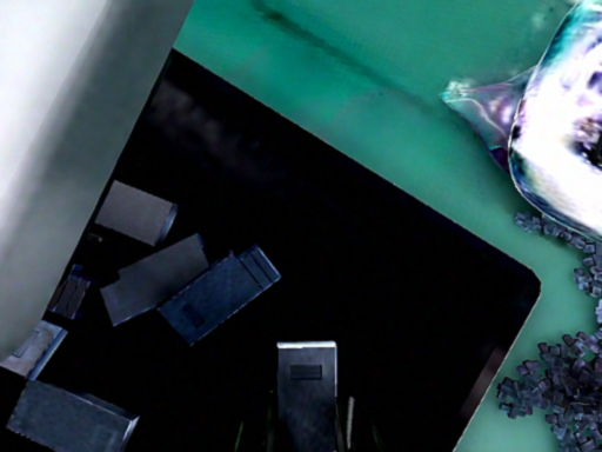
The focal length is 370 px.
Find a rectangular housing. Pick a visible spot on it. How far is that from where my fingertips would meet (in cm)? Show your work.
Where the fingertips would meet: pixel (306, 392), depth ~ 12.6 cm
Rectangular housing: pixel (202, 306), depth ~ 13.5 cm
Forward = object depth - fingertip depth = 13.5 - 12.6 = 0.9 cm
Right of the fingertips ~ -3.7 cm
Down from the fingertips ~ -2.7 cm
Distance = sqrt(forward**2 + right**2 + down**2) = sqrt(0.9**2 + (-3.7)**2 + (-2.7)**2) = 4.7 cm
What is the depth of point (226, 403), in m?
0.138
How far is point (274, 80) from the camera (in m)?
0.168
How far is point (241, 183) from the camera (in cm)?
15.4
